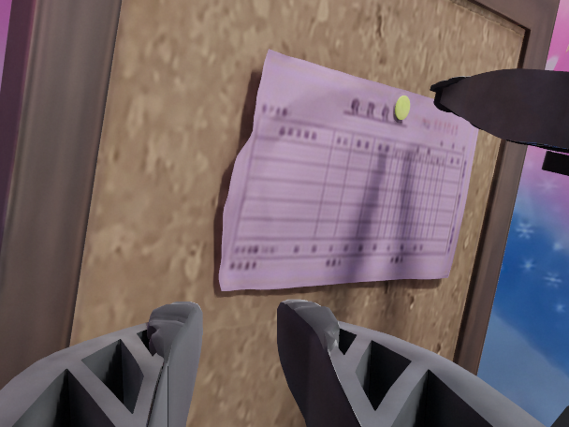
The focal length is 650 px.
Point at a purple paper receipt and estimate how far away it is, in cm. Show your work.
Location: (340, 186)
Endpoints: (326, 284), (375, 81)
Size in the image = √((375 - 326)² + (284 - 81)²) = 209 px
Real size ≈ 8.6 cm
Distance = focal length × real size / size in the image = 650 × 8.6 / 209 = 26.7 cm
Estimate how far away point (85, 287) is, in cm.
19.1
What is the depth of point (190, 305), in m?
0.115
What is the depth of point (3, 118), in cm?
17.1
